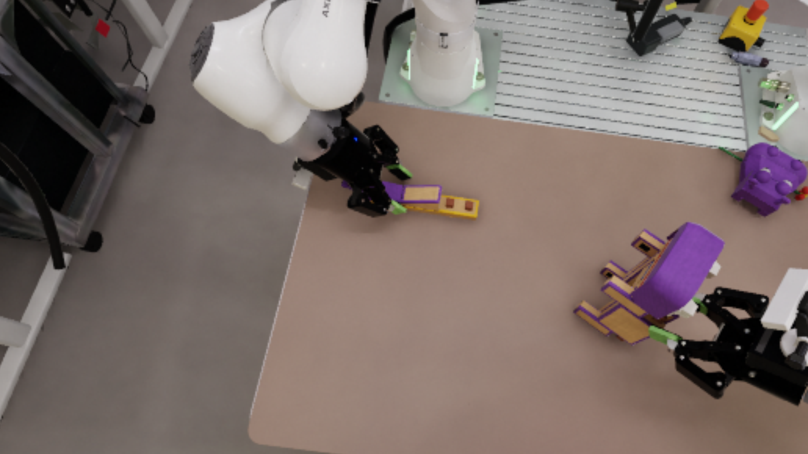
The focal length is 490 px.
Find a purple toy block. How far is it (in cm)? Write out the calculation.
Position in the image: (694, 255)
Edge pixels: (649, 312), (706, 228)
Apparent size = sqrt((706 - 649)^2 + (312 - 228)^2) = 102 px
Actual size: about 12.0 cm
Distance = focal length * actual size / apparent size = 490 * 12.0 / 102 = 57.6 cm
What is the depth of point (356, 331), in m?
0.744
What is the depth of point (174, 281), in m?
1.624
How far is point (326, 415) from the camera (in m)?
0.698
